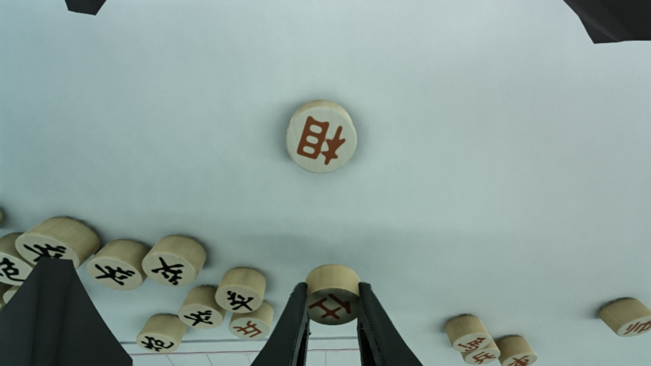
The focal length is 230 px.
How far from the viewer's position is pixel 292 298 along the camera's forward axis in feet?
0.284

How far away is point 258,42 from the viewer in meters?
0.076

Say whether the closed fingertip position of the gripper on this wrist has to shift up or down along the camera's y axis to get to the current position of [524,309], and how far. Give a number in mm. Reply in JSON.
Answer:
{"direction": "down", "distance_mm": 38}

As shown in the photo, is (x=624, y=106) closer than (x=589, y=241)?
Yes

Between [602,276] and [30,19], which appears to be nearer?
[30,19]

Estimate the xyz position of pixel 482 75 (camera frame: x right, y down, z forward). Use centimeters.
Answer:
(5.6, -3.8, 8.2)

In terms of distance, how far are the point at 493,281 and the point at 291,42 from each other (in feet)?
0.554

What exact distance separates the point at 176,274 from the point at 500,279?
0.182 meters

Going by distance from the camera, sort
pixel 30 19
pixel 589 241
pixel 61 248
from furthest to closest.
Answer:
pixel 589 241 → pixel 61 248 → pixel 30 19

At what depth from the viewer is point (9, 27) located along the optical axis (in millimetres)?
72

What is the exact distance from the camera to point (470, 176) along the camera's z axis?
0.104 m

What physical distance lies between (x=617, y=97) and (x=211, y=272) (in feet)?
0.653

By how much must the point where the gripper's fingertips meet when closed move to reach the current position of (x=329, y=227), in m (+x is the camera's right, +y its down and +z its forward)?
(-0.001, -0.025, 0.016)

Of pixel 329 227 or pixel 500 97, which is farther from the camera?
pixel 329 227

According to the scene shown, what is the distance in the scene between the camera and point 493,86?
0.277 feet

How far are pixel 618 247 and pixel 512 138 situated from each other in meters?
0.108

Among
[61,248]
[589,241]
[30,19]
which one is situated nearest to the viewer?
[30,19]

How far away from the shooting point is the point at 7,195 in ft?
0.338

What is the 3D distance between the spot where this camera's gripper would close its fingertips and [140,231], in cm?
9.9

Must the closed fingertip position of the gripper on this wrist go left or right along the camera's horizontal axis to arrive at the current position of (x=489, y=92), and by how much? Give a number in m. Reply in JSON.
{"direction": "right", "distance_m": 0.058}

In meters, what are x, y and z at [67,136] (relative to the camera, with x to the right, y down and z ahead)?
(-0.100, -0.018, 0.090)

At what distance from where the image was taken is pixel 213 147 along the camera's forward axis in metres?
0.094

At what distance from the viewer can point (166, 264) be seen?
0.357 feet

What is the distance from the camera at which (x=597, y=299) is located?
154mm

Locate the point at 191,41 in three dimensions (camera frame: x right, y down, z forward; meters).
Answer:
(-0.044, -0.046, 0.075)

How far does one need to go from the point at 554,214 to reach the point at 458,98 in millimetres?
85

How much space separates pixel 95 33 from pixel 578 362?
379mm
